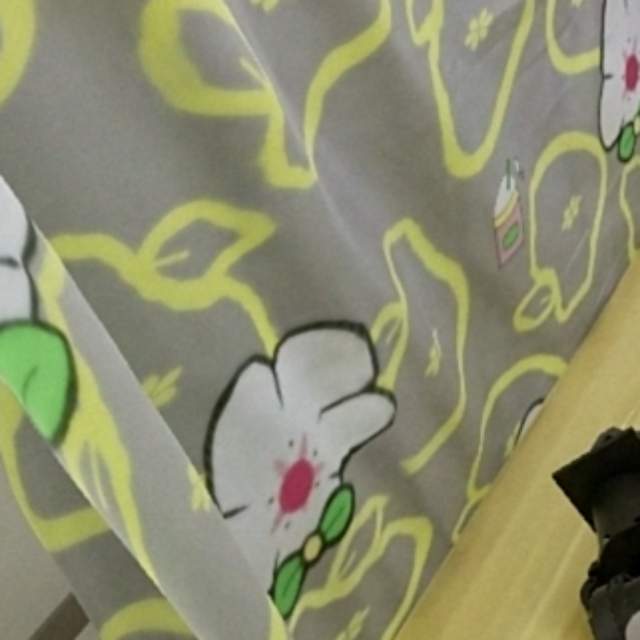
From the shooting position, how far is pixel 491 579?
0.807 metres

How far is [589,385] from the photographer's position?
0.930m

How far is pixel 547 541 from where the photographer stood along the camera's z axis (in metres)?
0.818

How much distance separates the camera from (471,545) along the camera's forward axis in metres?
0.836

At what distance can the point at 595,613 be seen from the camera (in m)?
0.533

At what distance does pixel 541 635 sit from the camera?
76.0 centimetres

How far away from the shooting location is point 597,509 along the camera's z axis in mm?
634

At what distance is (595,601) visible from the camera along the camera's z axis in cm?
54.1

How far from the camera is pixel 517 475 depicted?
2.873ft
